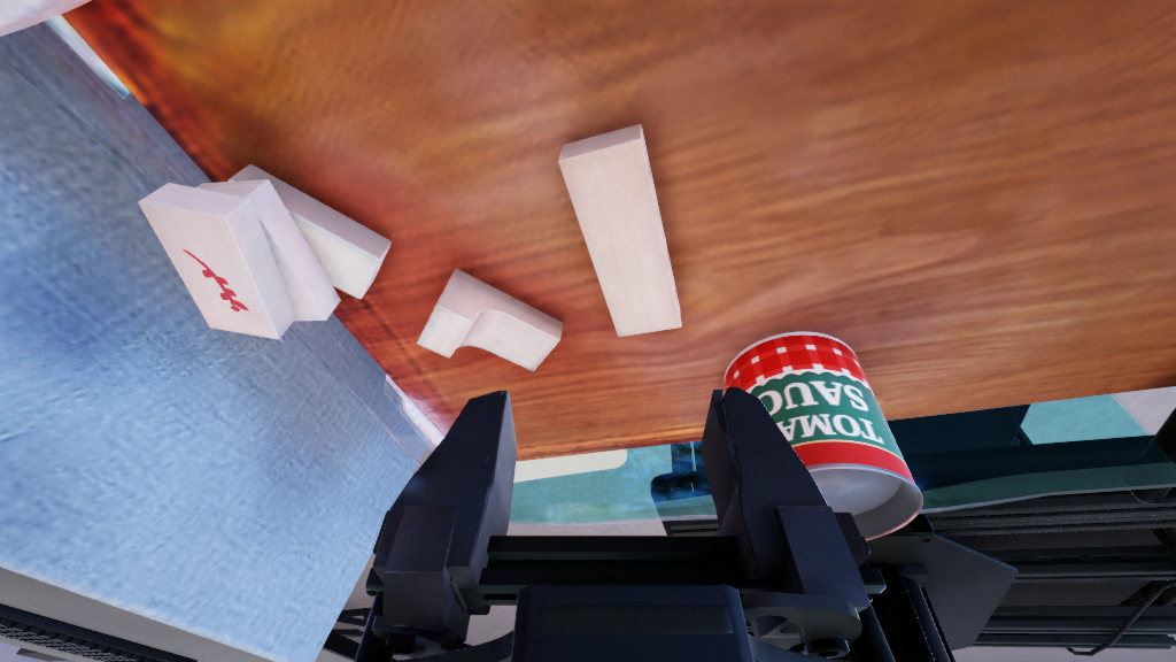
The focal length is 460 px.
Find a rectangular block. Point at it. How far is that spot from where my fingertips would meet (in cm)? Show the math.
Where the fingertips would meet: at (609, 406), depth ~ 12.7 cm
Rectangular block: at (239, 254), depth ~ 16.7 cm
Ahead = object depth - fingertip depth = 16.7 - 12.7 = 4.0 cm
Right of the fingertips ~ -13.2 cm
Down from the fingertips ~ -4.8 cm
Distance = sqrt(ahead**2 + right**2 + down**2) = sqrt(4.0**2 + (-13.2)**2 + (-4.8)**2) = 14.6 cm
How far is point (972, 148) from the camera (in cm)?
16.5
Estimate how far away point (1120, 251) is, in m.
0.188
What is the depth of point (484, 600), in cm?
9.3
